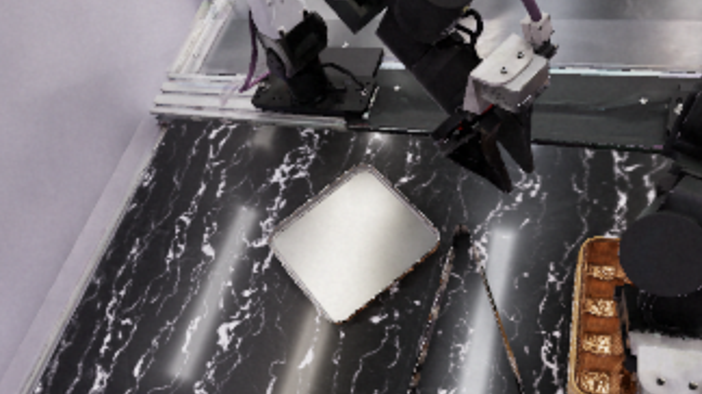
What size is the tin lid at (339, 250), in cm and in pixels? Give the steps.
True size ~ 19.4 cm
Endpoints: (296, 285), (407, 197)
Size in pixels = sqrt((407 - 296)**2 + (285 - 197)**2) = 142 px
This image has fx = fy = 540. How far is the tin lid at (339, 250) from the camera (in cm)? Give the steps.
Depth = focal length * true size / size in pixels = 540 * 19.4 / 142 = 73.8 cm
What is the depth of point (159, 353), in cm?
73.9
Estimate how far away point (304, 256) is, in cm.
75.2
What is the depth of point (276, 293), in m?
0.737
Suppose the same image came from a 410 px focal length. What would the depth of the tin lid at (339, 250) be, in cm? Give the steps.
Depth = focal length * true size / size in pixels = 410 * 19.4 / 142 = 56.0 cm
